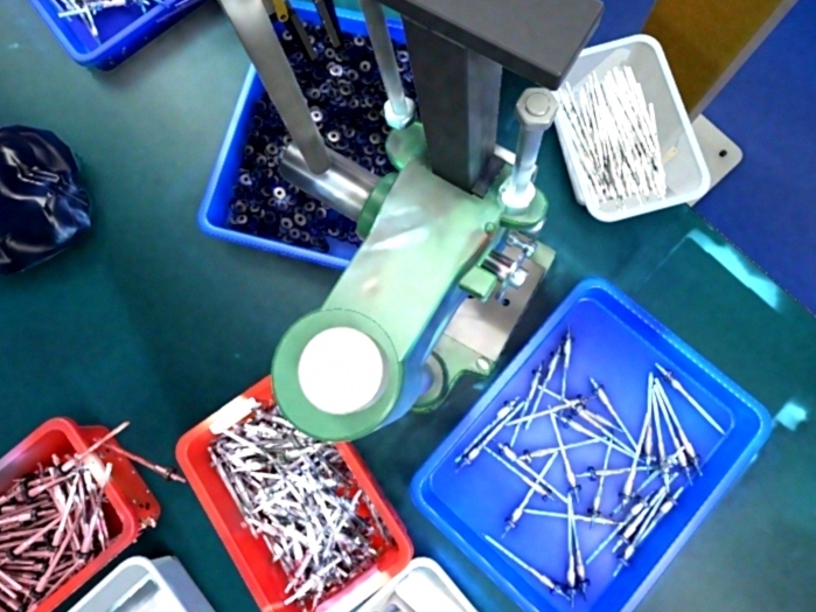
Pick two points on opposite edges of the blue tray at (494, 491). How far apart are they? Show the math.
Actual span ≈ 29.6 cm
Edge pixels: (493, 581), (685, 343)
Apparent span = √((685 − 493)² + (581 − 343)²) = 306 px
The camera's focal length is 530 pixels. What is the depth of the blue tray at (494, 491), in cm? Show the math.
Depth = focal length × actual span ÷ apparent span = 530 × 29.6 ÷ 306 = 51.3 cm
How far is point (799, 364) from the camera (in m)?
0.560
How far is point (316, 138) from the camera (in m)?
0.265
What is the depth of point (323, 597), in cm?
50.7
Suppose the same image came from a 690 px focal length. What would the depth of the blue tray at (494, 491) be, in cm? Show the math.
Depth = focal length × actual span ÷ apparent span = 690 × 29.6 ÷ 306 = 66.7 cm
